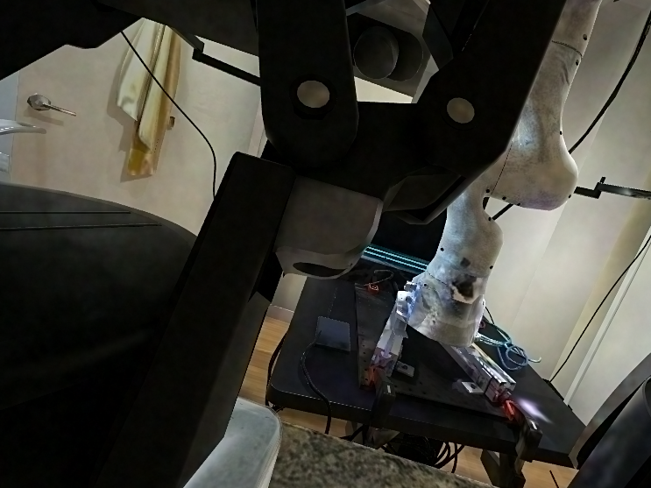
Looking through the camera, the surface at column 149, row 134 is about 67.9 inches away.
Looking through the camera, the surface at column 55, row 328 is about 1.2 inches away.
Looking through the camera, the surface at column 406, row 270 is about 37.4 inches away.
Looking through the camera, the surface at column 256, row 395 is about 62.0 inches away.
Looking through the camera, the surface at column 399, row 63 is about 6.2 inches away.
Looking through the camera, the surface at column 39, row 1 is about 2.5 inches away.
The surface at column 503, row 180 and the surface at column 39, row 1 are 22.2 inches apart.
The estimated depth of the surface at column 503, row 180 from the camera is 19.6 inches.
